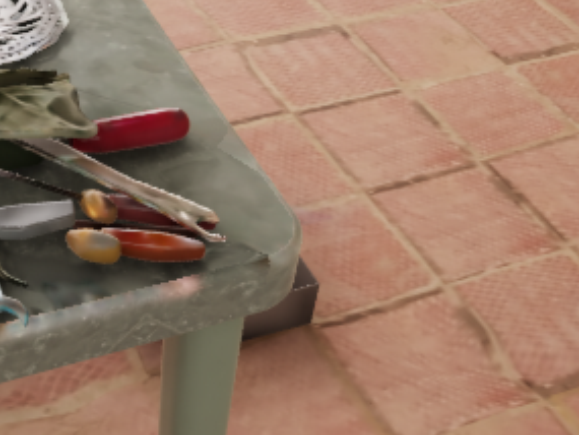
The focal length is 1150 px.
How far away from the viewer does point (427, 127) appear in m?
2.335

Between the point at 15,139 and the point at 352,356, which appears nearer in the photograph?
the point at 15,139

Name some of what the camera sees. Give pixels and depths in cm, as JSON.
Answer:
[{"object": "green rag", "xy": [31, 108], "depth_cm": 93.9}]

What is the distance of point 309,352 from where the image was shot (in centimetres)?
181.2

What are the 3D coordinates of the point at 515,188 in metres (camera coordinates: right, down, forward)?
(0.435, -0.057, 2.216)

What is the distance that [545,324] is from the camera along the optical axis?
6.349ft

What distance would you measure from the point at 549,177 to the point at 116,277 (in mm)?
1517

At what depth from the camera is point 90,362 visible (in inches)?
68.24

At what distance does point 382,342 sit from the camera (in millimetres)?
1851

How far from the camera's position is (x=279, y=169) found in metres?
2.162

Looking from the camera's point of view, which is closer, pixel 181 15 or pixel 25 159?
pixel 25 159

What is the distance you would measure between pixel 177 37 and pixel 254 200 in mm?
1555

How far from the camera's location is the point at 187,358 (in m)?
1.025

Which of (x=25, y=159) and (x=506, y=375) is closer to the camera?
(x=25, y=159)

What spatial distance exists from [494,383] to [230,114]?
0.790 metres

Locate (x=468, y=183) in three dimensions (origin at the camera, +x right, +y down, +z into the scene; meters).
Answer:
(0.343, -0.064, 2.206)

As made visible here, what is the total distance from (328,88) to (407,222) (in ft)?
1.420

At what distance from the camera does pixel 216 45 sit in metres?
2.467
